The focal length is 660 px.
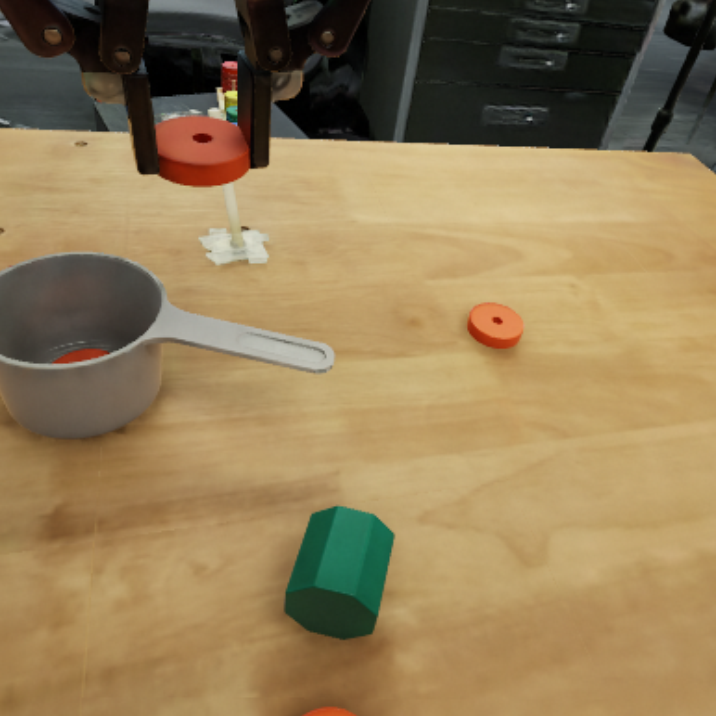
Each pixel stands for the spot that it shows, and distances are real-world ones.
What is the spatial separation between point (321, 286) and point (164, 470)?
17.3 cm

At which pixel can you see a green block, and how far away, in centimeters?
(347,549), 27.0 centimeters

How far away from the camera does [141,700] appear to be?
0.261m

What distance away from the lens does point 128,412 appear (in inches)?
13.37

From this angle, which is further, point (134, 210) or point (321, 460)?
point (134, 210)

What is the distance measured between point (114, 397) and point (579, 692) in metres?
0.245

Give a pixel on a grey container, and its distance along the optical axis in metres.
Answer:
(89,392), 0.313 metres

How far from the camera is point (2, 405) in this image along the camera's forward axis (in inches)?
13.81

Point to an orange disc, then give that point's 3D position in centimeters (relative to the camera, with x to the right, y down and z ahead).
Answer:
(182, 141), at (-6.4, -8.0, 24.1)

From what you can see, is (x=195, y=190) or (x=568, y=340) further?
(x=195, y=190)

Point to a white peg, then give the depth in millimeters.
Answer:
(234, 242), 464 millimeters

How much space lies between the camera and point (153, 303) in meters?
0.354

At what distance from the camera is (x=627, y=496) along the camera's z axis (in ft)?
1.159

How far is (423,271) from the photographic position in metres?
0.481

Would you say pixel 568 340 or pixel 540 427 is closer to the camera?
pixel 540 427

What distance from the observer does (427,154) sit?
24.50 inches

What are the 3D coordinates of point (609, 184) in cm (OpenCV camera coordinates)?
(25.2, -17.4, 62.9)

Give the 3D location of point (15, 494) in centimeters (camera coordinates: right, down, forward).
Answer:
(-15.4, 6.1, 31.6)

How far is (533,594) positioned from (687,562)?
8.8 centimetres

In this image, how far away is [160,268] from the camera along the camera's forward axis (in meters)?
0.446

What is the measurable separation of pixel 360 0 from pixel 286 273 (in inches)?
10.17
